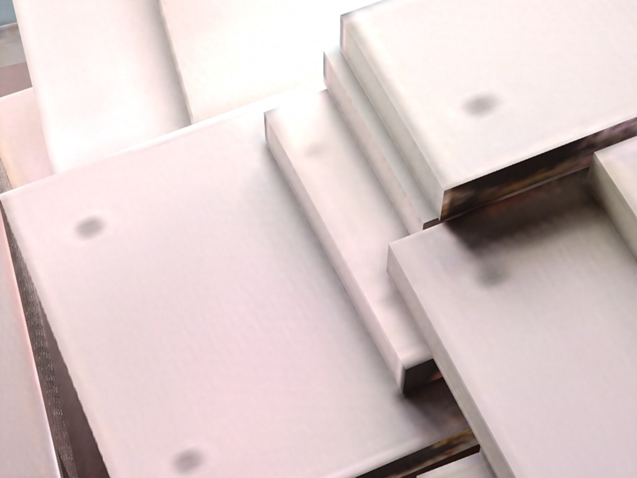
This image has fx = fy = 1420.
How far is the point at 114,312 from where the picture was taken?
481 mm.
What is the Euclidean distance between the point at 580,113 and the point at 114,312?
168 mm.
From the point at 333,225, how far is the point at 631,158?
100 mm.
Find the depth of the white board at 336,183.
486 mm.
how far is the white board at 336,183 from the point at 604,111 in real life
93 mm.
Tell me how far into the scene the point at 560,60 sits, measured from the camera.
468 mm.
